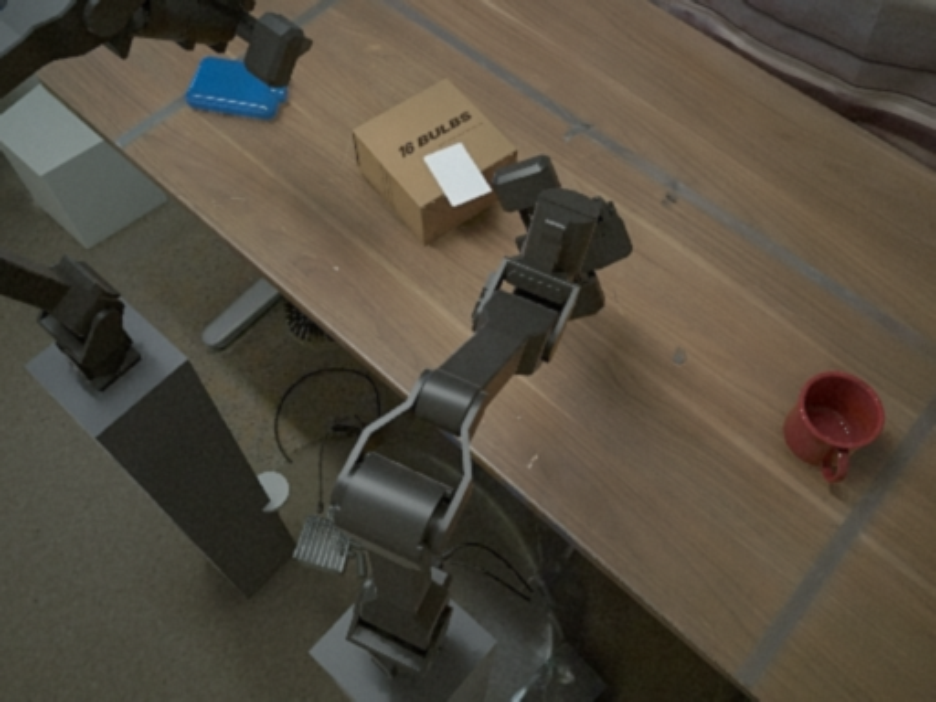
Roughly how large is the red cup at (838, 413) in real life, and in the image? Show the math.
Physical size ≈ 11.0 cm
Endpoints: (802, 460), (863, 382)
Size in the image = √((863 - 802)² + (460 - 382)²) = 99 px
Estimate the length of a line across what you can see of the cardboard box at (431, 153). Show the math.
Physical size ≈ 17.6 cm
Endpoints: (391, 108), (481, 209)
Size in the image = √((481 - 391)² + (209 - 108)²) = 135 px
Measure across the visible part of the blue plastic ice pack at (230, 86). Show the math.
Physical size ≈ 13.7 cm
Endpoints: (192, 80), (286, 96)
Size in the image = √((286 - 192)² + (96 - 80)²) = 95 px
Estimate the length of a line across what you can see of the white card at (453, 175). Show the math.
Physical size ≈ 5.4 cm
Endpoints: (440, 184), (475, 163)
Size in the image = √((475 - 440)² + (184 - 163)²) = 41 px
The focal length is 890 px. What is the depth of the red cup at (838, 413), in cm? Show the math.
Depth = focal length × physical size / size in the image = 890 × 11.0 / 99 = 98.9 cm
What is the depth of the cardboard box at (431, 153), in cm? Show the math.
Depth = focal length × physical size / size in the image = 890 × 17.6 / 135 = 116.0 cm
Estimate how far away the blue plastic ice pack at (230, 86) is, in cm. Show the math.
Depth = focal length × physical size / size in the image = 890 × 13.7 / 95 = 128.3 cm
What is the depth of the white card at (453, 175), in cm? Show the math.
Depth = focal length × physical size / size in the image = 890 × 5.4 / 41 = 117.2 cm
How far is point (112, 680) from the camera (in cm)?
173.3
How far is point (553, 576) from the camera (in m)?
1.836
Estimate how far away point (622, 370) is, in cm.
108.7
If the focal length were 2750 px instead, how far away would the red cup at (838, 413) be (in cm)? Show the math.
Depth = focal length × physical size / size in the image = 2750 × 11.0 / 99 = 305.6 cm
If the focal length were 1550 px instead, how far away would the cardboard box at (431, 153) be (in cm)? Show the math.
Depth = focal length × physical size / size in the image = 1550 × 17.6 / 135 = 202.1 cm
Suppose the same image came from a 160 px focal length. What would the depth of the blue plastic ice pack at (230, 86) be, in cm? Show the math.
Depth = focal length × physical size / size in the image = 160 × 13.7 / 95 = 23.1 cm
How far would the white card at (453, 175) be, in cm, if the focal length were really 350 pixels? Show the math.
Depth = focal length × physical size / size in the image = 350 × 5.4 / 41 = 46.1 cm
